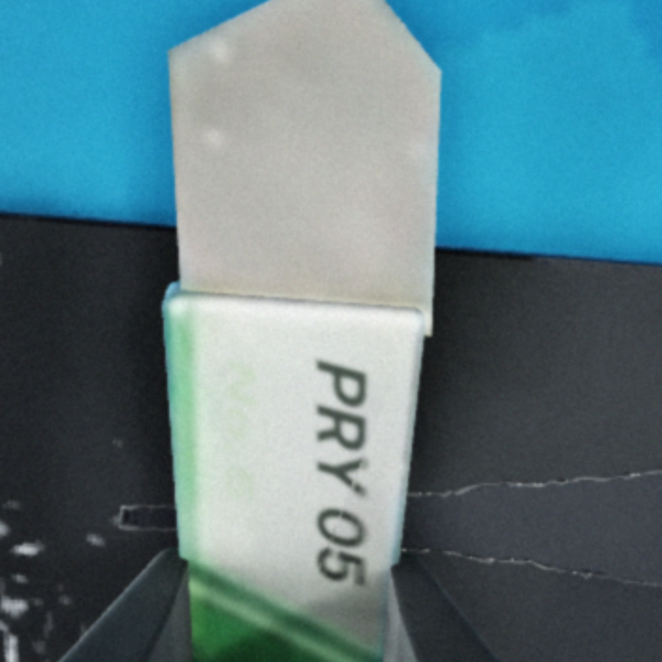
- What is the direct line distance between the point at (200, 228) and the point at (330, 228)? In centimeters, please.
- Approximately 1.1 cm.
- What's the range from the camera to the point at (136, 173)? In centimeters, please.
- Approximately 10.4 cm.
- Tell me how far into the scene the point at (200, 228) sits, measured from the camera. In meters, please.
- Approximately 0.090 m.
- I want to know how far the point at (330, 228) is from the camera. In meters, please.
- Approximately 0.090 m.
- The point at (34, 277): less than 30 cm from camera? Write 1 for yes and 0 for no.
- 1
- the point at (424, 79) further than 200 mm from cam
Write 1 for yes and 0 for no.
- 0
